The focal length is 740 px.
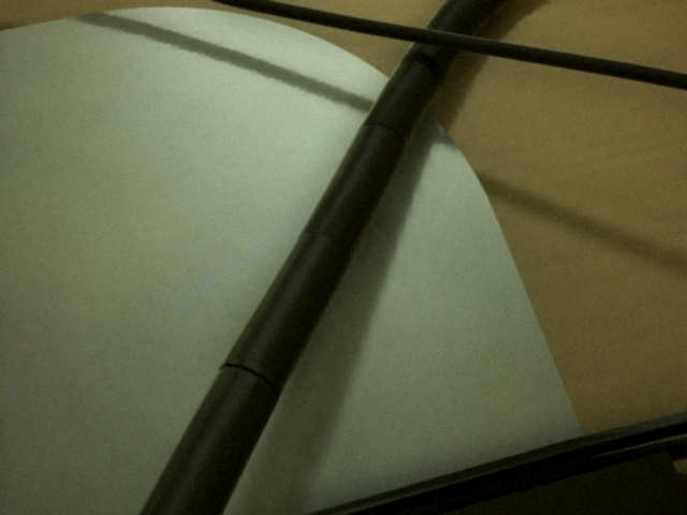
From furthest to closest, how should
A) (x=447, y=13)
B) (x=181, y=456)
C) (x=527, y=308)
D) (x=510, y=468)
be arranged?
(x=447, y=13) → (x=527, y=308) → (x=510, y=468) → (x=181, y=456)

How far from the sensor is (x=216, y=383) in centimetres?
13.8

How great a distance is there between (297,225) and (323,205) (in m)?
0.026

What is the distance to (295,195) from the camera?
0.193 m

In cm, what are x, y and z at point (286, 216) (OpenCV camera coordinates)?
(-1.5, -1.1, 19.0)

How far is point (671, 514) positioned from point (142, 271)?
0.130m

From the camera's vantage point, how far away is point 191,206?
0.629ft

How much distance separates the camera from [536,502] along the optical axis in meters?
0.150

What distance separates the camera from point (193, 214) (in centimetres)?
19.1

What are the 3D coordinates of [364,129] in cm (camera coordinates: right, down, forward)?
(0.5, -3.1, 17.9)

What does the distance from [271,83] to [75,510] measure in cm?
12.0

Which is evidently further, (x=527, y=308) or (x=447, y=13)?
(x=447, y=13)

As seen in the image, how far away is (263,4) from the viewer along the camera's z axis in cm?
20.2

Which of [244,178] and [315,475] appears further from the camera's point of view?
[244,178]

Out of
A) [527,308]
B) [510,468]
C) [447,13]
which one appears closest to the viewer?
[510,468]

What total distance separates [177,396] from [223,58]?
9.8cm

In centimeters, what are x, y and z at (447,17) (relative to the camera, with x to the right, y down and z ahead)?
(2.9, -6.6, 20.5)

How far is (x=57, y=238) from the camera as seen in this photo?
0.188 metres

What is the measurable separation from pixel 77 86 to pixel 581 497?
166mm

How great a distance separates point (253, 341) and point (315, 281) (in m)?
0.019

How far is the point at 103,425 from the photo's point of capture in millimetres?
168

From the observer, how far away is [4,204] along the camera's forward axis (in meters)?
0.192
